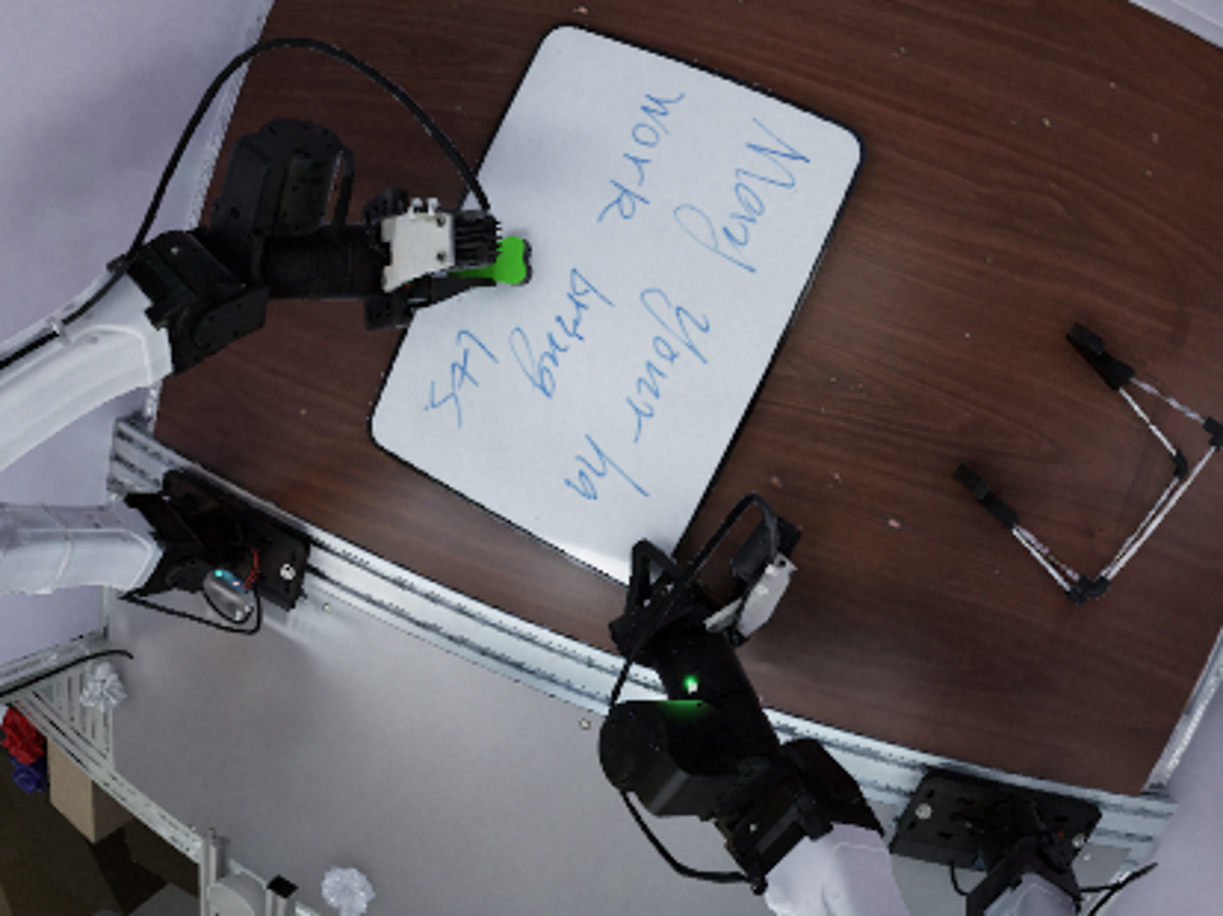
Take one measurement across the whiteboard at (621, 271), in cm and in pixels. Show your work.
Real size ~ 41.7 cm
Edges: (505, 525), (714, 71)
Size in the image = sqrt((714 - 505)**2 + (525 - 71)**2) = 500 px
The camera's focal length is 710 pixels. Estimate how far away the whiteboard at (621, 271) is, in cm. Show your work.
Depth = focal length * real size / size in the image = 710 * 41.7 / 500 = 59.2 cm
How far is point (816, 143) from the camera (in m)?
0.518
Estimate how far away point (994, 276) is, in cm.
49.2
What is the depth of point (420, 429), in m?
0.604
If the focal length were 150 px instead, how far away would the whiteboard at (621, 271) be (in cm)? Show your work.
Depth = focal length * real size / size in the image = 150 * 41.7 / 500 = 12.5 cm
